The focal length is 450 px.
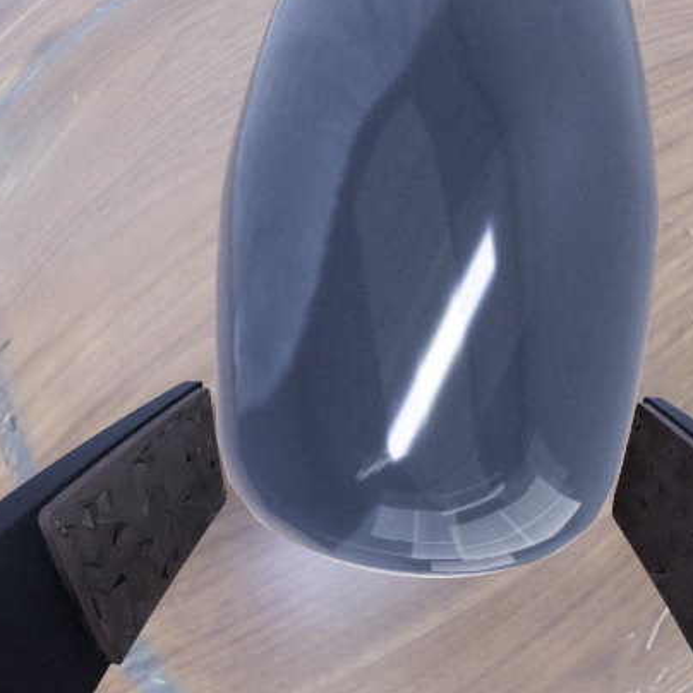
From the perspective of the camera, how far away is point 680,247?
0.13 meters

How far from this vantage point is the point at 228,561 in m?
0.14

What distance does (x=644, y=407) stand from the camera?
0.07 meters

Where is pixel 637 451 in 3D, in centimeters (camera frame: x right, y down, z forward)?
(5.2, 1.8, 6.7)

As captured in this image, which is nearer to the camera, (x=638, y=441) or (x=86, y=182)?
(x=638, y=441)

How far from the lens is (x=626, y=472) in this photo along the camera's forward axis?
0.228 ft

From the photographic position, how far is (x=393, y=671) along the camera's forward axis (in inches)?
5.03

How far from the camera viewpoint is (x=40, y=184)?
0.18 metres

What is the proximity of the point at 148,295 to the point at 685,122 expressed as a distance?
0.23m

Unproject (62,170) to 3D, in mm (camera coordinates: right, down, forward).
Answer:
(-136, -88, 177)

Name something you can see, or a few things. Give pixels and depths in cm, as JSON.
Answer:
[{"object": "dark grey container", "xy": [427, 119], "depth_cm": 5.1}]

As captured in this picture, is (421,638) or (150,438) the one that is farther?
(421,638)

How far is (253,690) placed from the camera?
0.13 meters

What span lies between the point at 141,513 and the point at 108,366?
4.73 inches

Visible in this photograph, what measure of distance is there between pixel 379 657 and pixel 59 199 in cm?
23.3

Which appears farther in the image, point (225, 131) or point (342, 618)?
point (225, 131)

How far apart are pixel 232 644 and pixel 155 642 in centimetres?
3.6

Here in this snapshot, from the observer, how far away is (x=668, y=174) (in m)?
0.14
